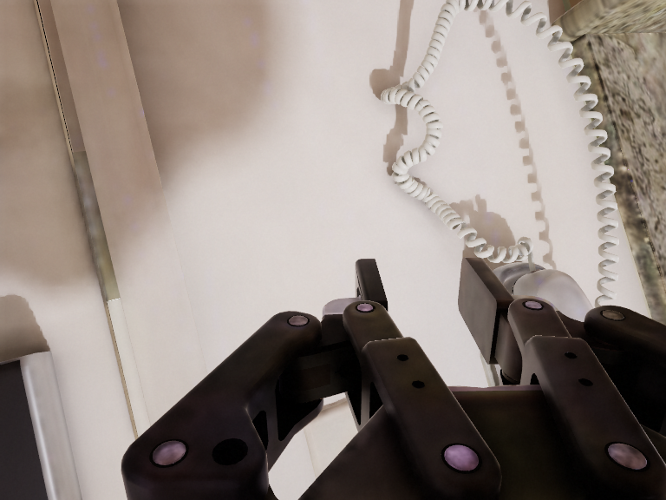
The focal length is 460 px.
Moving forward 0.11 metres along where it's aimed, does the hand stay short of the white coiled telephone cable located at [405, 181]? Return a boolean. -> true
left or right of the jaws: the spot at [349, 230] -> left
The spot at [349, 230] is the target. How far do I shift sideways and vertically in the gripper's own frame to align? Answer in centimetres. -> left by 1.8 centimetres and down by 3.2 centimetres
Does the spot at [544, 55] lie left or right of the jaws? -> right
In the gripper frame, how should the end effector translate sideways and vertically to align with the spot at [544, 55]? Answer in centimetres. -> right by 17.7 centimetres and up by 9.1 centimetres
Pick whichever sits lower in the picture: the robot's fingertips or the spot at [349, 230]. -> the robot's fingertips
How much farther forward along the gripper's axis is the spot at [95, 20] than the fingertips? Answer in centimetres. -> about 15.4 centimetres
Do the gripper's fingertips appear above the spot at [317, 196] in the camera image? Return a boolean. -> false
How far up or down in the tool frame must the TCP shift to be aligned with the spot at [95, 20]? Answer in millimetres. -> up by 103 millimetres
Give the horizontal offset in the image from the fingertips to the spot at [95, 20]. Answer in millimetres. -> left by 173 millimetres
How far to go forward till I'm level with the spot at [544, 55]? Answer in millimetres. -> about 327 millimetres
